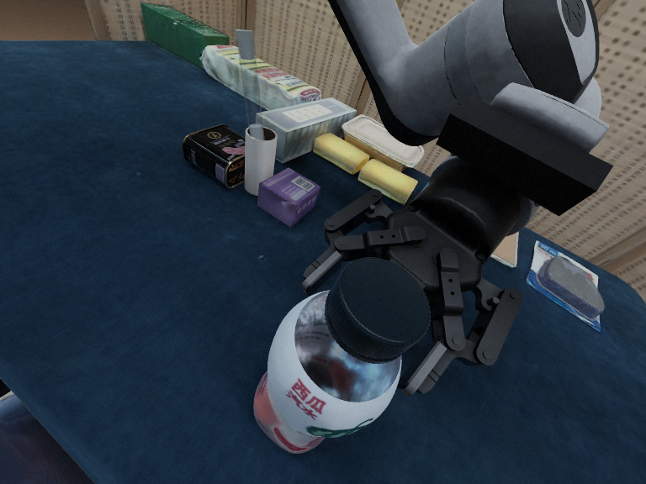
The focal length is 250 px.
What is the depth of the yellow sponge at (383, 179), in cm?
49.1
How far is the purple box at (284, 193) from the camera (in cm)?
39.5
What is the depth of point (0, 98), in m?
0.42
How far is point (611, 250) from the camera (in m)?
0.77
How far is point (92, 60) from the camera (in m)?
0.58
